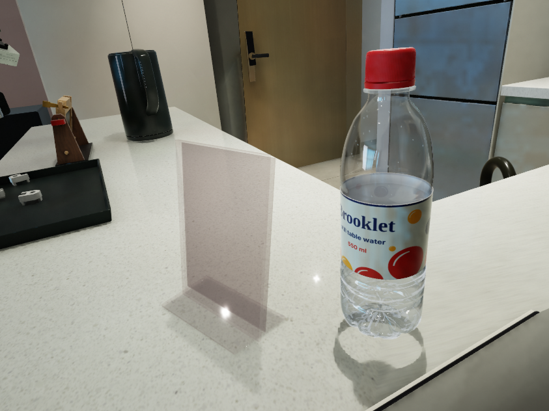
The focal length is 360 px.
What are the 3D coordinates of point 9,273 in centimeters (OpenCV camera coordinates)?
(-31.0, 8.0, 42.3)

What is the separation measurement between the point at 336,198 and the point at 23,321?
40.7 cm

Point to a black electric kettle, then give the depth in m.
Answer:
(142, 114), 1.010 m

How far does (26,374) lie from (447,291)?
0.357 m

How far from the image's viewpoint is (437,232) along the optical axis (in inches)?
16.78

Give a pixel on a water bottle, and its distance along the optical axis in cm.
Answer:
[382, 240], 23.9 cm

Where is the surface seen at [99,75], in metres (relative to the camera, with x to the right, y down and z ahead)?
(-1.114, -0.833, 2.307)

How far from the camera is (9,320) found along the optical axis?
13.48 inches

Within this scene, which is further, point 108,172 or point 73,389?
point 108,172

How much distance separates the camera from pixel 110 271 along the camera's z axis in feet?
1.339

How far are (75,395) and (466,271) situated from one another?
35.0 cm

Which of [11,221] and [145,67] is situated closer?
[11,221]

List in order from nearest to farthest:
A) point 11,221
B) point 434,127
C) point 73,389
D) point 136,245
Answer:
point 73,389 → point 136,245 → point 11,221 → point 434,127

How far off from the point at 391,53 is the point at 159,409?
0.269 meters

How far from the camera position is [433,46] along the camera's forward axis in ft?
5.633

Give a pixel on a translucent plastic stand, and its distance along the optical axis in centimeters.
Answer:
(210,177), 27.6 centimeters

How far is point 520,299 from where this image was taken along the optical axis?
0.311m

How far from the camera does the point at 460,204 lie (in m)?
0.490

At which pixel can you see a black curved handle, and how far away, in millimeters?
[486,175], 690 millimeters

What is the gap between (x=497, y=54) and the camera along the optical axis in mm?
1458

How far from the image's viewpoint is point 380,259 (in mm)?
245
